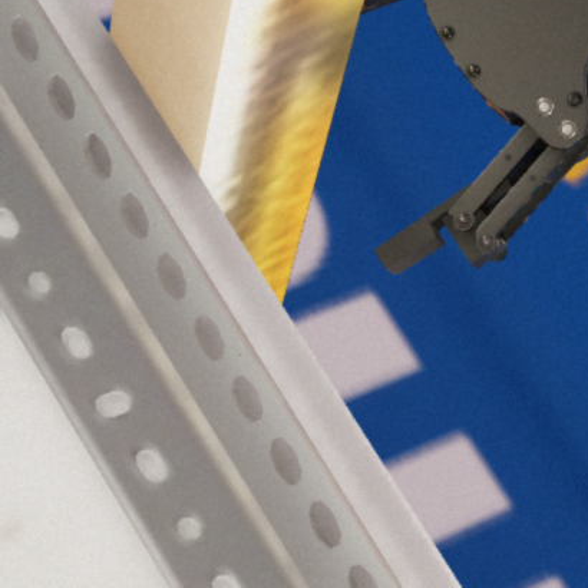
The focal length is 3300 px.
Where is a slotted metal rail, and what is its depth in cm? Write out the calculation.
Position in the image: (114, 317)
Endpoints: (43, 376), (207, 274)
Span in pixels = sqrt((207 - 43)**2 + (376 - 274)**2) = 193 px
True span ~ 5.1 cm
Depth = focal length * true span / span in pixels = 3300 * 5.1 / 193 = 87.2 cm
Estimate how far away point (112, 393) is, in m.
0.857
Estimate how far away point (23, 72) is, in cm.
88.1
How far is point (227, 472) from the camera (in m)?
0.857
